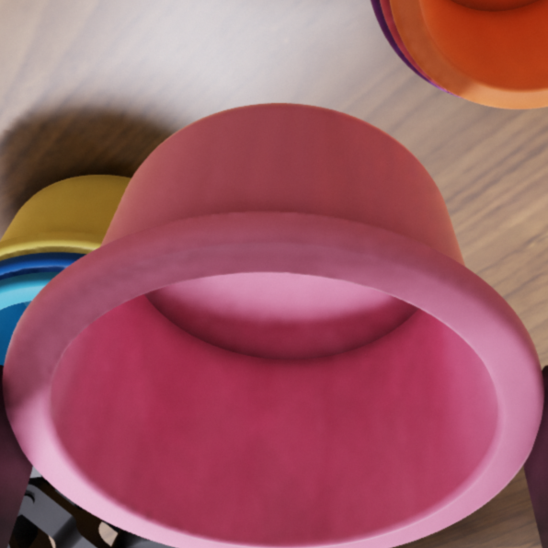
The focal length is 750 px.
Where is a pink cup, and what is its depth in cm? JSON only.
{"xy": [220, 294], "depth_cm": 13.8}
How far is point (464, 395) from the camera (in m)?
0.117
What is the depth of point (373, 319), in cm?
14.2
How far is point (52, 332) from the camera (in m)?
0.089
